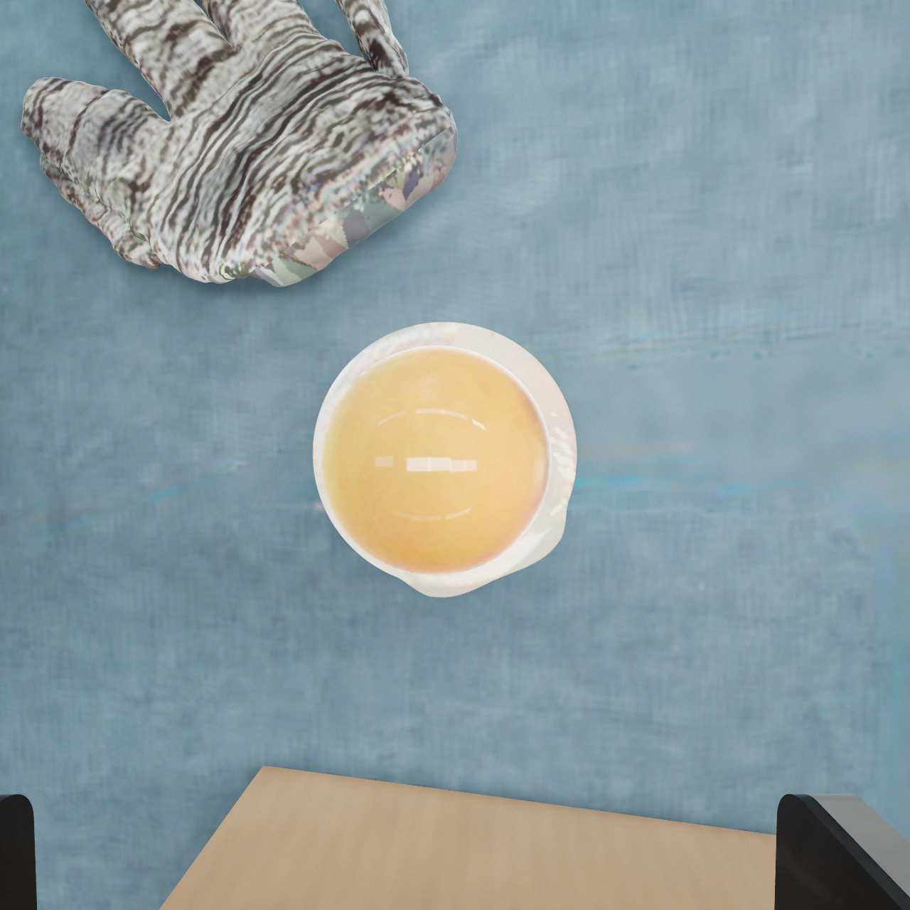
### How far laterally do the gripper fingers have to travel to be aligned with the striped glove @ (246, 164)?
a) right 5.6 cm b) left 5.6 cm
b

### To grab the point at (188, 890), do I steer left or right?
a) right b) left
b

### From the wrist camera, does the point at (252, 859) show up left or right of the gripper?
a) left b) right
a

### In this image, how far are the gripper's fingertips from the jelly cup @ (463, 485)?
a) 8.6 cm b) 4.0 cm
a

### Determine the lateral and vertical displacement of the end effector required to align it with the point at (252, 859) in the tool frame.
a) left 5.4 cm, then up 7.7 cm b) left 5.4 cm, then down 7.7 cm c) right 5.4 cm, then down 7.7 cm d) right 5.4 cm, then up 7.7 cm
b

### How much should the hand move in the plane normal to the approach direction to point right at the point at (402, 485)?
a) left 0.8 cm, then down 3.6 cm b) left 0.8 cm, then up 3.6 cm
b

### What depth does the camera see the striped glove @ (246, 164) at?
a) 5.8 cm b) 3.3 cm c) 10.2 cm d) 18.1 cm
d

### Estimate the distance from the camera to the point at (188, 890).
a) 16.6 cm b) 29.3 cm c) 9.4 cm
a

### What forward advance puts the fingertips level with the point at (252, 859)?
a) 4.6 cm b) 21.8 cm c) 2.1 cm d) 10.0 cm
d

